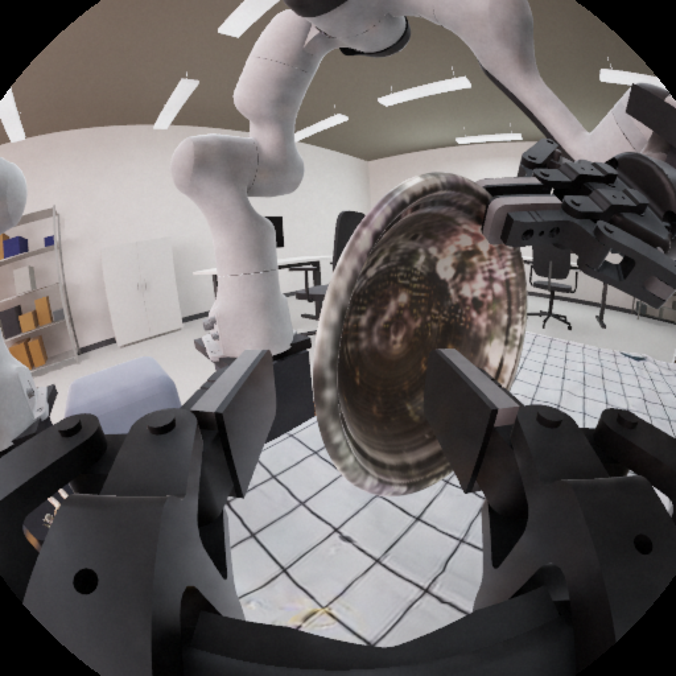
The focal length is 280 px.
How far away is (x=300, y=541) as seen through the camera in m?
0.16

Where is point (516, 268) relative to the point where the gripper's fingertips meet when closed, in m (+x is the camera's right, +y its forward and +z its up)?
(0.088, 0.044, 0.049)

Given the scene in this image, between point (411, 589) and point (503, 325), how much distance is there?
16.7cm

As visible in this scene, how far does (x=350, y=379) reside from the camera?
0.12 m

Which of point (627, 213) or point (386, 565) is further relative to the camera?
point (386, 565)

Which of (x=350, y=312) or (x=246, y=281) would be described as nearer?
(x=350, y=312)

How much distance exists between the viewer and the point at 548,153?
0.11m

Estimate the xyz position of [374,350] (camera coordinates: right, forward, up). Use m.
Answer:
(0.017, 0.132, -0.006)

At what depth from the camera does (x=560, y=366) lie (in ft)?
1.25

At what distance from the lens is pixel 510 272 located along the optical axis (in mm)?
126

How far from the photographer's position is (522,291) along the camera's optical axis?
128 millimetres

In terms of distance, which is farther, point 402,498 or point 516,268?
point 402,498

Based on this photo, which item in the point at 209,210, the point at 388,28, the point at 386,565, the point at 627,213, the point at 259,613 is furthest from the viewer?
the point at 209,210

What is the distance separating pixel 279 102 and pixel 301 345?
0.42m

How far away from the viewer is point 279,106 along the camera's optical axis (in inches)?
12.38

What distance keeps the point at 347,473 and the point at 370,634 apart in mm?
121

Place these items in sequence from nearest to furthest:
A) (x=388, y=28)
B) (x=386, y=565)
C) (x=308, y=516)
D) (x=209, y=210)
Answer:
(x=386, y=565) < (x=308, y=516) < (x=388, y=28) < (x=209, y=210)

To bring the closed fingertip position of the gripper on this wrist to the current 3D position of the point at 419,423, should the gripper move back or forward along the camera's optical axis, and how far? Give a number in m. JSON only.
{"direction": "forward", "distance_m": 0.061}

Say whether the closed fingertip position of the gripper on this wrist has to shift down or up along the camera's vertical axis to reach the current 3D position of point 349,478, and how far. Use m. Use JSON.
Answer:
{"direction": "down", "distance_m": 0.031}

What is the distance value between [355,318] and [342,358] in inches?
0.71

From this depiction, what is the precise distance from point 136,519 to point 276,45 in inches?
18.84

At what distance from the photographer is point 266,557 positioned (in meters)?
0.15

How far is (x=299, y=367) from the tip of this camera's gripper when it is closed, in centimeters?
44.6

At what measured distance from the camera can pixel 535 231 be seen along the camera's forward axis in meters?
0.09

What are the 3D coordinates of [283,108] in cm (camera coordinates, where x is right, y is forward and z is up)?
(-8.2, 32.2, 34.1)

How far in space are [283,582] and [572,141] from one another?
18.71 inches

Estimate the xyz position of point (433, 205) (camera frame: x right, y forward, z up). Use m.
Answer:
(0.034, 0.091, 0.048)
